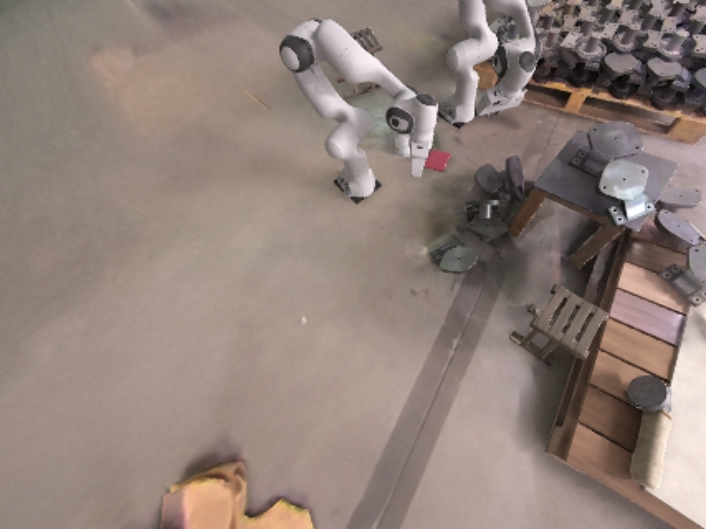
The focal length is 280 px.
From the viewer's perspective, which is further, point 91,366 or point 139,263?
point 139,263

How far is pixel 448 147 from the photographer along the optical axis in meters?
1.53

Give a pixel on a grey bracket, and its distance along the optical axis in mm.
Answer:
[678,227], 911 mm

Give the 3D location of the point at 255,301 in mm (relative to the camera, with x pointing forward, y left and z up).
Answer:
(1349, 431, -172)

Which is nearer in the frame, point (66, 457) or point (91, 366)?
point (66, 457)

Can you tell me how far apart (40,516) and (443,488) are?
4.722 ft

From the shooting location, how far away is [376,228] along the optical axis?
1393 millimetres

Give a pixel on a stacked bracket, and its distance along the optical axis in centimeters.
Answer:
(566,28), 132.1 centimeters

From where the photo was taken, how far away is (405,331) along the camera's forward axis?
1.15 meters

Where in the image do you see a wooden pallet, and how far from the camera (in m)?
(690, 124), 1.189 m

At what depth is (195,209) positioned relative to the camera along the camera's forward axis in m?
1.69

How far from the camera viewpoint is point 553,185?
0.95 m

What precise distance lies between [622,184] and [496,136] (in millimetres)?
826

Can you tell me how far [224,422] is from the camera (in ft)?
3.75

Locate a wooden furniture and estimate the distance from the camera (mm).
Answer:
(561, 190), 935 mm

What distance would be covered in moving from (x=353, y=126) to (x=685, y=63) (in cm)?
154.3

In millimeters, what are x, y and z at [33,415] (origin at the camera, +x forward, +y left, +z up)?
(1322, 1307, -630)

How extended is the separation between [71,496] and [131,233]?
1.17 m

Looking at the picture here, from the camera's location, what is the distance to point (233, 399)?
46.23 inches

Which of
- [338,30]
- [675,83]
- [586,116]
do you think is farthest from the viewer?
[586,116]

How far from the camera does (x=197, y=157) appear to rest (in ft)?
6.19
